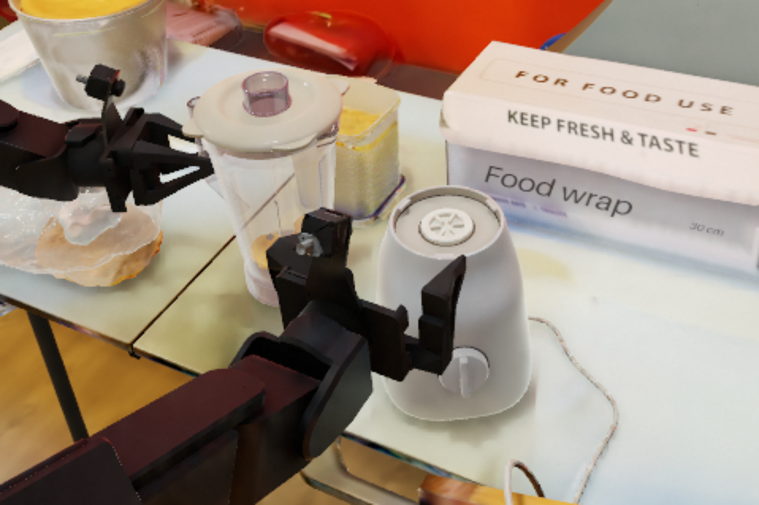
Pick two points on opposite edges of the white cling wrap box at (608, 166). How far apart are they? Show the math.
Actual size ≈ 19.4 cm
Opposite edges: (595, 240), (627, 65)
Apparent size = sqrt((627 - 595)^2 + (240 - 65)^2) = 178 px
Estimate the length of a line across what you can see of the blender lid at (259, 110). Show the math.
Actual size ≈ 13.7 cm
Opposite edges: (193, 110), (342, 110)
Apparent size = 342 - 193 = 149 px
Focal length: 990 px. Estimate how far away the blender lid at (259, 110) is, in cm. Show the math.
Distance = focal length * actual size / apparent size = 990 * 13.7 / 149 = 91.0 cm
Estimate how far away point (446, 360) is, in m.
0.709
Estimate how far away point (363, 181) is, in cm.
108.3
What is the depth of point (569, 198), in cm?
105.3
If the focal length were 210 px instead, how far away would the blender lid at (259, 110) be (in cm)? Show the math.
Distance = focal length * actual size / apparent size = 210 * 13.7 / 149 = 19.3 cm
